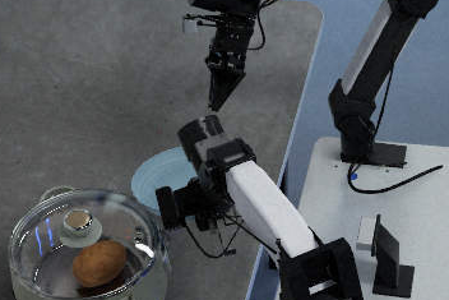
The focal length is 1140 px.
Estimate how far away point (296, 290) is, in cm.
130.4
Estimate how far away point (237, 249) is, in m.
1.931
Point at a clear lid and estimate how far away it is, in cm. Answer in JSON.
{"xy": [72, 258], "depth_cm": 173.4}
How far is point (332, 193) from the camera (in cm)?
199.8
